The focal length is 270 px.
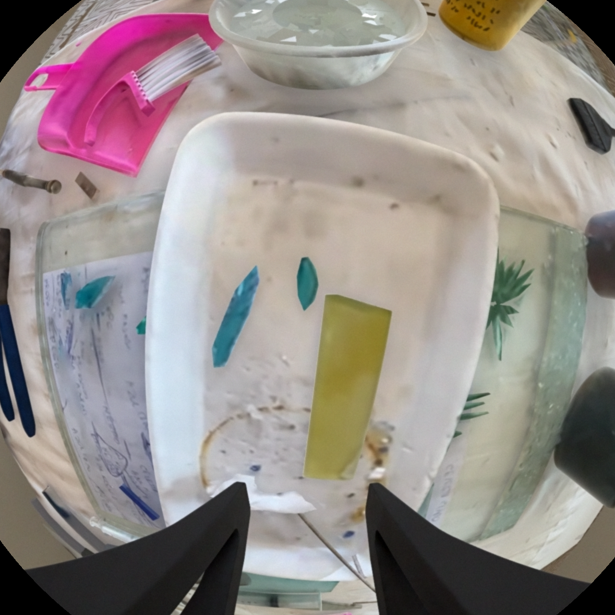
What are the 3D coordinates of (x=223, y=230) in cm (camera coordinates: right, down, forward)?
(-3.8, -3.5, 11.4)

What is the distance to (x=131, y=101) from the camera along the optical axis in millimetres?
112

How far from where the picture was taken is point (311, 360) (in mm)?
119

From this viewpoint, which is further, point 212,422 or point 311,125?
point 212,422

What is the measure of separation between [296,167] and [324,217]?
0.028 meters

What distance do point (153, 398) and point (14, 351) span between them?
0.578ft

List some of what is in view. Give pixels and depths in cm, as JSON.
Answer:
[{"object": "pink brush", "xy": [187, 67], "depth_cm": 10.3}, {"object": "yellow strip", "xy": [332, 406], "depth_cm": 11.6}]

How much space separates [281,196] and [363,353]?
78 mm

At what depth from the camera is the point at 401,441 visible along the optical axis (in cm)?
12.3

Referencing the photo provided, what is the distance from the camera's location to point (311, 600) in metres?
0.135

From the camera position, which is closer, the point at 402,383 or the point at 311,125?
the point at 311,125

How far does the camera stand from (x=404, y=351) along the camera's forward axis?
11.8 cm

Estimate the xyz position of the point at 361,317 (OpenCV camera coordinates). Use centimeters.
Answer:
(2.3, 0.4, 11.2)

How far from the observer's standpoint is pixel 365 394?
0.116m

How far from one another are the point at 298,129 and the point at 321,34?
0.063 metres

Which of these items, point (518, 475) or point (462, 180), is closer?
point (462, 180)

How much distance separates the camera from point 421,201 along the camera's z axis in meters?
0.112

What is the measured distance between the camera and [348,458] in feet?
0.390
